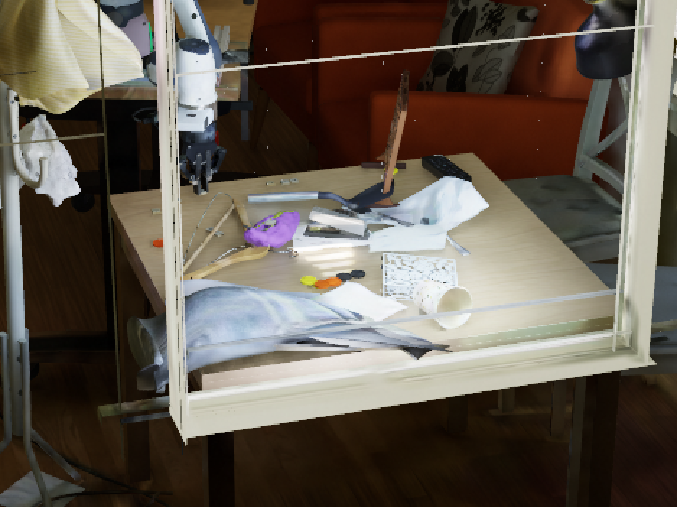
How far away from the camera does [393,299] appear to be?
157.43 inches

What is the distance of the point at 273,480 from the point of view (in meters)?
4.78

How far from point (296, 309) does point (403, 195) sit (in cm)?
78.4

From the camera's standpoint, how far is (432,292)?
3.89 meters

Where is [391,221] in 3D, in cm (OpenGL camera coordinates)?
(11.8, 7.0, -431.0)

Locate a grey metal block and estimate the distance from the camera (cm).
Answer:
[351,230], 425.9 cm

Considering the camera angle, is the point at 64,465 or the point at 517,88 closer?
the point at 64,465

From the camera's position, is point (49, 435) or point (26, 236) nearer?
point (49, 435)

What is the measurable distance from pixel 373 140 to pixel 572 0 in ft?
2.29

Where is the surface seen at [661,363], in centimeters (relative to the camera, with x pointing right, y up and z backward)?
(74.1, -25.1, -447.3)

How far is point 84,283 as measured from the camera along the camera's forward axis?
5.76m

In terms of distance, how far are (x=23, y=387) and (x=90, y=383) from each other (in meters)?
0.88

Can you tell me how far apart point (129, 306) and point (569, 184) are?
1.33 m

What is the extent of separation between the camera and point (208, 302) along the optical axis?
3803mm

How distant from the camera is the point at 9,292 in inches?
167.55

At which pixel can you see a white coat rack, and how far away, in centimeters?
[10,213], 417.4 centimeters

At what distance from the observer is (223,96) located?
188.88 inches

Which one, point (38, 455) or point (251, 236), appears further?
point (38, 455)

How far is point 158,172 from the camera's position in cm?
604.7
